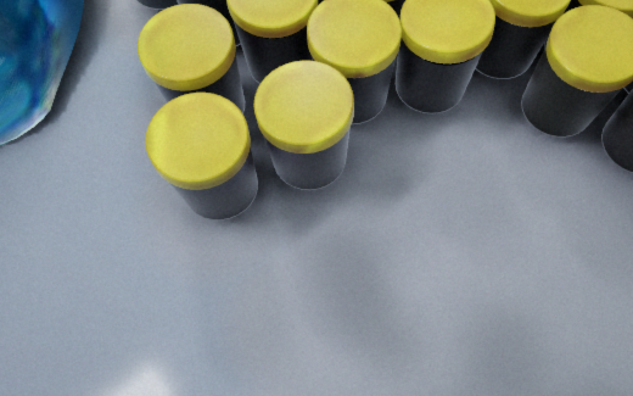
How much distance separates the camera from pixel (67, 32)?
That's 11.0 inches.
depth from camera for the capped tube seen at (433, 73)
The camera is 9.3 inches from the capped tube seen at (433, 73).
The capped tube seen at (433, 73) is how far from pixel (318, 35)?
Roughly 1.7 inches.
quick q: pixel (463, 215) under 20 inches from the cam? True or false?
true
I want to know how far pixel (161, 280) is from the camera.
Roughly 9.7 inches from the viewpoint.
